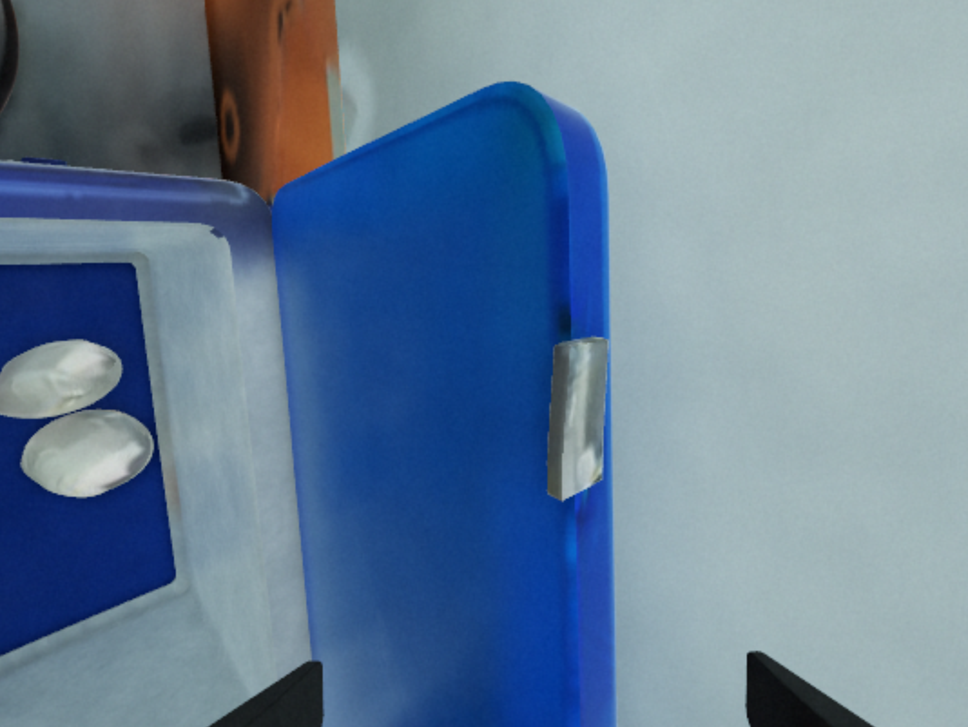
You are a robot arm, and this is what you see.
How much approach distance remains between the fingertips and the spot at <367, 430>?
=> About 6.0 inches.
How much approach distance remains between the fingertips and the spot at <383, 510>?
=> About 5.7 inches.
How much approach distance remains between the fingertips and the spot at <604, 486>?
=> About 2.2 inches.
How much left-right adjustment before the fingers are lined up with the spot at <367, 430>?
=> 3.7 inches left to line up with the spot at <367, 430>.
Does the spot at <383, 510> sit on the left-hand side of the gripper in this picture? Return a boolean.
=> true
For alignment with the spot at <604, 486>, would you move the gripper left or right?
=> Looks like right.
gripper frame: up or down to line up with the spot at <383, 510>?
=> To aim directly at the spot at <383, 510>, the end effector must shift, in its own frame, down.
